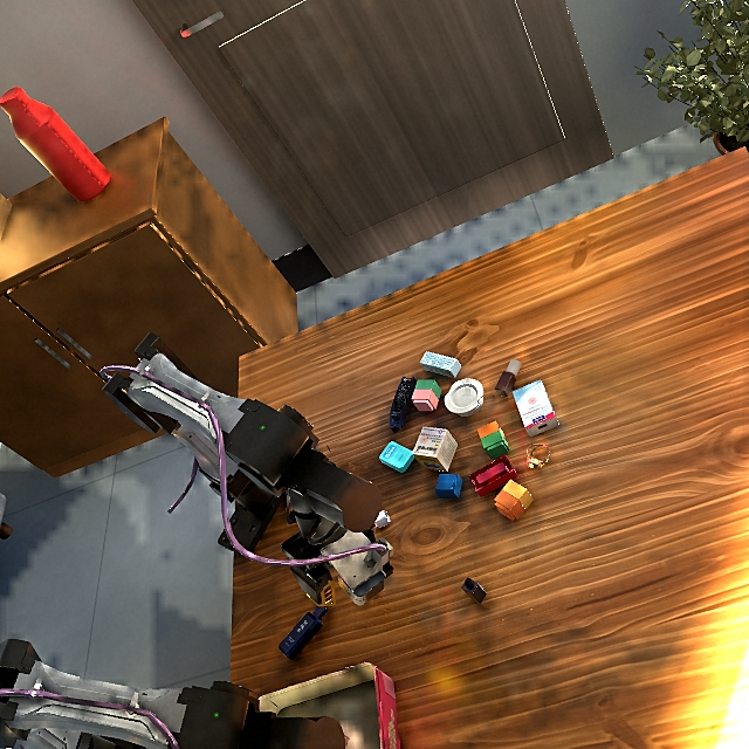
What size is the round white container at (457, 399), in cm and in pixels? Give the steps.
Physical size ~ 6.5 cm
Edge pixels: (444, 397), (483, 397)
Size in the image = 483 - 444 = 39 px
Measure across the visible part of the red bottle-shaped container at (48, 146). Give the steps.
Physical size ~ 11.9 cm
Edge pixels: (36, 158), (69, 127)
Size in the image = sqrt((69 - 36)**2 + (158 - 127)**2) = 45 px
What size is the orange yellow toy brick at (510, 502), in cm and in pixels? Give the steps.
Physical size ~ 4.8 cm
Edge pixels: (502, 513), (523, 486)
Size in the image = sqrt((523 - 502)**2 + (513 - 486)**2) = 34 px
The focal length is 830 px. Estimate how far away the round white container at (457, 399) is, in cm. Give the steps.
Depth = focal length * physical size / size in the image = 830 * 6.5 / 39 = 138.3 cm
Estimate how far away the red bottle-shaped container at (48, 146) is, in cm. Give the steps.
Depth = focal length * physical size / size in the image = 830 * 11.9 / 45 = 219.5 cm
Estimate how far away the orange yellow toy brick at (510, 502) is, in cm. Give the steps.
Depth = focal length * physical size / size in the image = 830 * 4.8 / 34 = 117.2 cm
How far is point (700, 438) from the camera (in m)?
1.133
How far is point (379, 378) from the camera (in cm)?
146.9
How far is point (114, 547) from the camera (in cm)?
262.5
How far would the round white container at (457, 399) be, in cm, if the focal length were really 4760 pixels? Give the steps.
Depth = focal length * physical size / size in the image = 4760 * 6.5 / 39 = 793.3 cm
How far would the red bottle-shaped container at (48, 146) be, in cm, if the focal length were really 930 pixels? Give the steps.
Depth = focal length * physical size / size in the image = 930 * 11.9 / 45 = 245.9 cm
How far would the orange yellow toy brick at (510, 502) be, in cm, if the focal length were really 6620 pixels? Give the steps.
Depth = focal length * physical size / size in the image = 6620 * 4.8 / 34 = 934.6 cm
